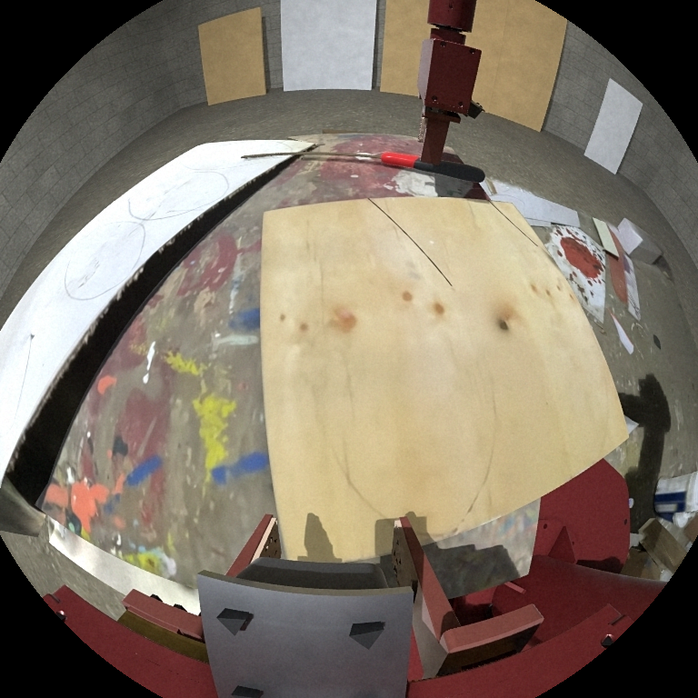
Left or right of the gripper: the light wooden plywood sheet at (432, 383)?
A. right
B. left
A
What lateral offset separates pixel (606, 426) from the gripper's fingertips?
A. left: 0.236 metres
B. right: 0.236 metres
B
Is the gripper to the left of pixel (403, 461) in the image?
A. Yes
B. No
A
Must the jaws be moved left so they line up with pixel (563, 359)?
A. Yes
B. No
B
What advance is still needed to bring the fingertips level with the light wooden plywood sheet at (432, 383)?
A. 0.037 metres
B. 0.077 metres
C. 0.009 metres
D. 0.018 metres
B
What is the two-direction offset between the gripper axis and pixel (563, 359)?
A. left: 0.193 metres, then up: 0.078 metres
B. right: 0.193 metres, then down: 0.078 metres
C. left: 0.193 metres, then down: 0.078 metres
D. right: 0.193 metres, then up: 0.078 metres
D
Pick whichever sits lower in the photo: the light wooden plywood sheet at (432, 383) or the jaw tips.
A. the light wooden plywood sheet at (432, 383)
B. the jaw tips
B
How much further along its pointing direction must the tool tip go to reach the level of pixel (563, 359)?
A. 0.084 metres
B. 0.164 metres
A
